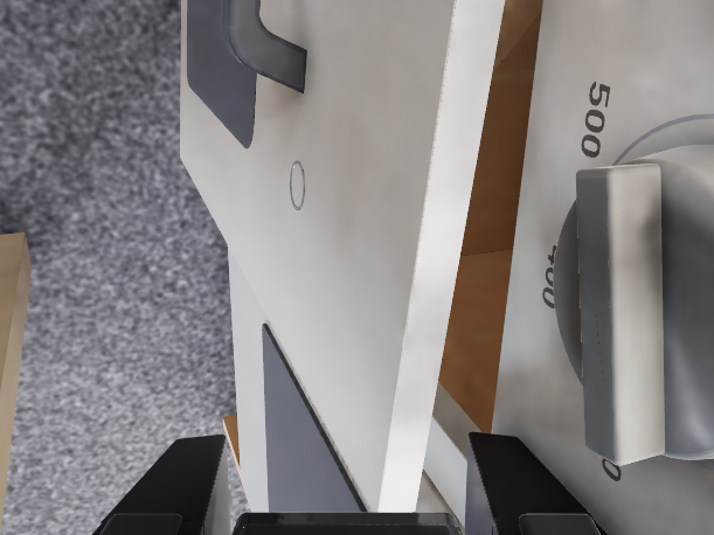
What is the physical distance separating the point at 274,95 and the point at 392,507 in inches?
5.24

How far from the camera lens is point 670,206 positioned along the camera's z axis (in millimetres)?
87

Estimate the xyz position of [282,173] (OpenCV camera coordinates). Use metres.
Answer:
(-0.024, -0.030, 0.216)

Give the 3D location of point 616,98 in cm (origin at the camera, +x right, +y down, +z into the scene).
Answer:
(4.2, -2.7, 10.9)

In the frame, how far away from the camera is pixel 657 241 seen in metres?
0.09

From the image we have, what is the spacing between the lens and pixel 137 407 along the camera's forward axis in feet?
2.01

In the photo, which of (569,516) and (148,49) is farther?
(148,49)

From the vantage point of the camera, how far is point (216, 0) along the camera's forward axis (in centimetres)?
29.8

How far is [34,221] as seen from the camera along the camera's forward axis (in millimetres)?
517

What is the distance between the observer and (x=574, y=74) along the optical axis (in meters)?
0.12

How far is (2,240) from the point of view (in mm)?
502

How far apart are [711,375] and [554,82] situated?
61 mm

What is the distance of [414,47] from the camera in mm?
128

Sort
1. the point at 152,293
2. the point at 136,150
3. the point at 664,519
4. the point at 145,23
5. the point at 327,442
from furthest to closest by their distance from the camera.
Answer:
the point at 152,293 > the point at 136,150 > the point at 145,23 > the point at 327,442 > the point at 664,519

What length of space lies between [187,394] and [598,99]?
567mm

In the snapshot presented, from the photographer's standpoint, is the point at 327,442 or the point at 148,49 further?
the point at 148,49

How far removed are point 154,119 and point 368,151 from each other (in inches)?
16.15
